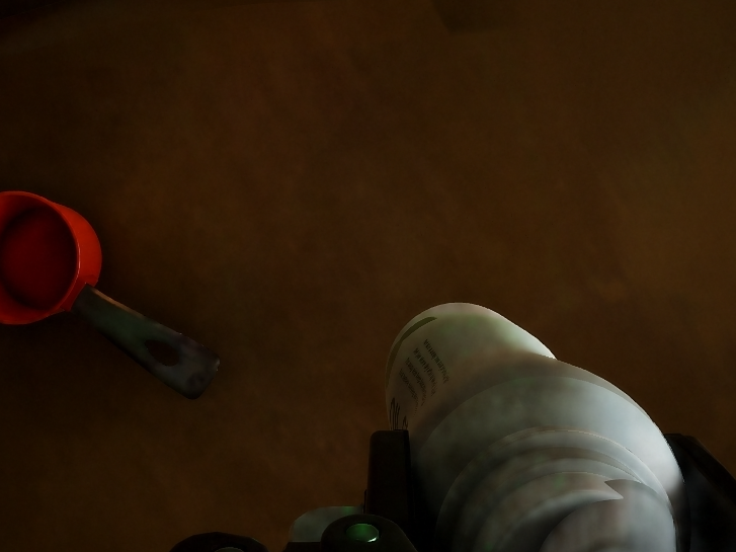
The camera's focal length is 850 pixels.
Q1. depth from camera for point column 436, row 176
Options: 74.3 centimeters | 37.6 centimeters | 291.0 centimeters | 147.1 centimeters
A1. 37.6 centimeters

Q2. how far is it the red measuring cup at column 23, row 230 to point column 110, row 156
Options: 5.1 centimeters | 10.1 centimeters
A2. 5.1 centimeters

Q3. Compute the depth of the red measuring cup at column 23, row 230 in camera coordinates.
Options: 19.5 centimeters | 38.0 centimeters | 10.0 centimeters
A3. 38.0 centimeters

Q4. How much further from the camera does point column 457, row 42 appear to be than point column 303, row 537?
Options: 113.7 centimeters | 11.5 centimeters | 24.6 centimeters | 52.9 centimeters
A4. 24.6 centimeters

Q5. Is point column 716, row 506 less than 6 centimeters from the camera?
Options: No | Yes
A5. No

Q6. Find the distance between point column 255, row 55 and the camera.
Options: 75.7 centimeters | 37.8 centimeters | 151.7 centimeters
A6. 37.8 centimeters

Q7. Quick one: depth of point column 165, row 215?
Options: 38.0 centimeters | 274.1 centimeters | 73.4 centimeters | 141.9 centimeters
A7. 38.0 centimeters

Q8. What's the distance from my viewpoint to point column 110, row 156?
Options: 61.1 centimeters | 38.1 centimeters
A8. 38.1 centimeters

